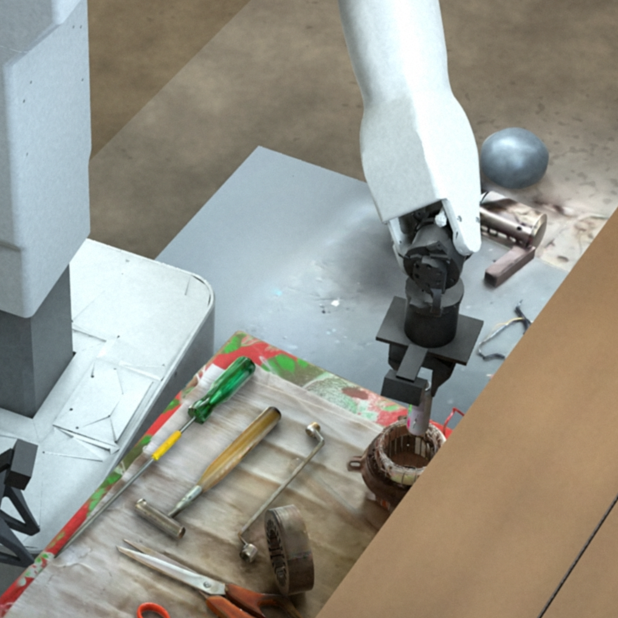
<question>Is the green handled screwdriver at (243, 369) more distant from the camera than 7 m?</question>
<answer>no</answer>
<question>Depth of the brown motor stator at (298, 558) from the viewer? Report lengths in metres.</question>
<answer>2.50 m</answer>
<question>Can you tell how far point (462, 229) is from the camera? Report lengths in metres.</question>
<answer>2.34 m</answer>
<question>Under 1 m from the camera, the wooden handled hammer at (236, 457)?</question>
<answer>no</answer>
<question>Is point (307, 431) located more distant from the camera compared to point (25, 472)?</question>
<answer>yes</answer>
<question>How far is point (119, 518) from me, looking through this camera? Report lengths in metres.</question>
<answer>2.62 m</answer>
